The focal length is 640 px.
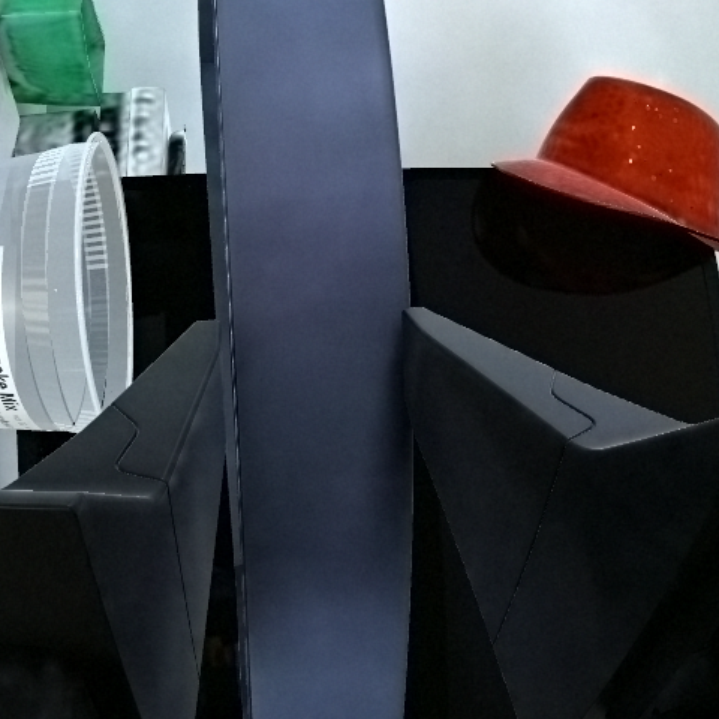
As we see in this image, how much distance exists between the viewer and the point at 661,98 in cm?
42.0

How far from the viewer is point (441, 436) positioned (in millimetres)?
96

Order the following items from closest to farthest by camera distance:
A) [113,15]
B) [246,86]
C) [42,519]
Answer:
[42,519], [246,86], [113,15]

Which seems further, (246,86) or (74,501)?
(246,86)

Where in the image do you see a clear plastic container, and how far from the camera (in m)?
(14, 337), 0.173 m

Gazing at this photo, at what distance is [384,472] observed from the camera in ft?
0.366

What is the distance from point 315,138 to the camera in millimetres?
102

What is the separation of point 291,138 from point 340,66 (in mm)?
16

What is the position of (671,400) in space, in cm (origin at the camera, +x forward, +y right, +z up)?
(49.7, 26.1, -4.1)

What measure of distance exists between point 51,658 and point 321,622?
79mm

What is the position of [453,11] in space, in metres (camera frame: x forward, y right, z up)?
(0.732, 0.136, 0.435)

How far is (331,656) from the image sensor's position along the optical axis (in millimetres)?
114

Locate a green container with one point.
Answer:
(35, 50)

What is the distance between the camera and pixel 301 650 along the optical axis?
0.112m

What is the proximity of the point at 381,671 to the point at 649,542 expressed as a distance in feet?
0.259

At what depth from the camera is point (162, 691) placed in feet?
0.182

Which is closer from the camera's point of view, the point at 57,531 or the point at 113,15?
the point at 57,531

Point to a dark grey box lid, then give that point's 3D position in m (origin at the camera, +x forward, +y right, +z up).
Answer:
(343,670), at (0.114, -0.001, -0.060)

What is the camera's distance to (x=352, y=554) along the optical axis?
112 mm

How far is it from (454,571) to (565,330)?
19.4 cm

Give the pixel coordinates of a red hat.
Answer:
(647, 138)
